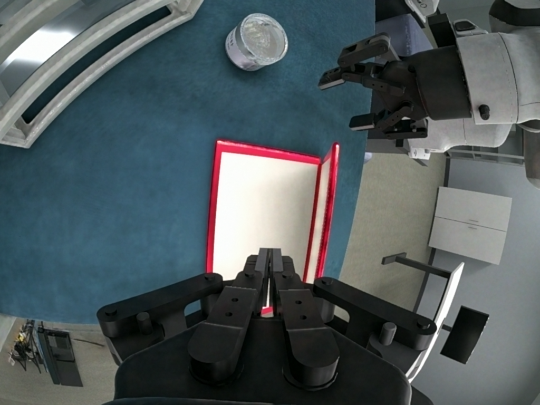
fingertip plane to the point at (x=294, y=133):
6.6 inches
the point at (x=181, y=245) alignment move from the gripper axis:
left by 3.7 inches, then down by 0.7 inches
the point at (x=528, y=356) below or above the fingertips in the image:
below
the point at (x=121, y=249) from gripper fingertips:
5.9 inches
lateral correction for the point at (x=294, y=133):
right
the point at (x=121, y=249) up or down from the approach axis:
down
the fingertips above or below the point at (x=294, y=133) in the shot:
below
